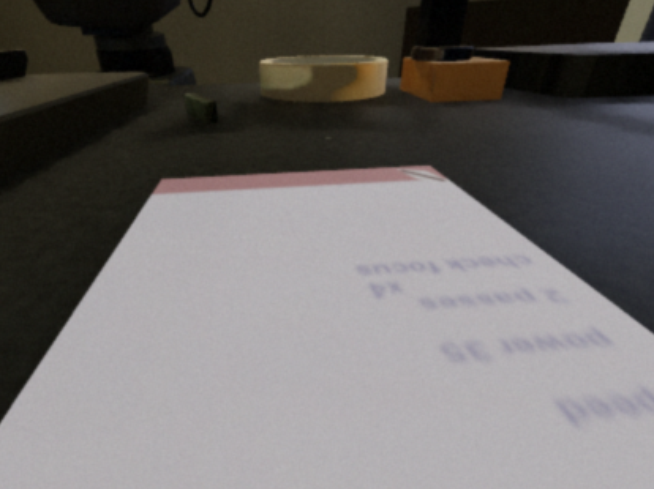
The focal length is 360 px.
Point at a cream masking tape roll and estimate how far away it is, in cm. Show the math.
Location: (327, 79)
Endpoints: (261, 78), (385, 78)
Span in the image = 385 - 261 = 124 px
Actual span ≈ 8.5 cm
Distance = focal length * actual span / span in the image = 360 * 8.5 / 124 = 24.7 cm
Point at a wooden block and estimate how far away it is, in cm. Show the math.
Location: (473, 79)
Endpoints: (401, 79), (505, 79)
Span in the image = 505 - 401 = 104 px
Actual span ≈ 6.8 cm
Distance = focal length * actual span / span in the image = 360 * 6.8 / 104 = 23.5 cm
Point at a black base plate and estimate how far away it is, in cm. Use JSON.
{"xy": [575, 60], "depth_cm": 22.0}
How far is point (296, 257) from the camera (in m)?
0.070
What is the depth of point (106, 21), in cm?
39.3
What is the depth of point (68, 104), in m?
0.150
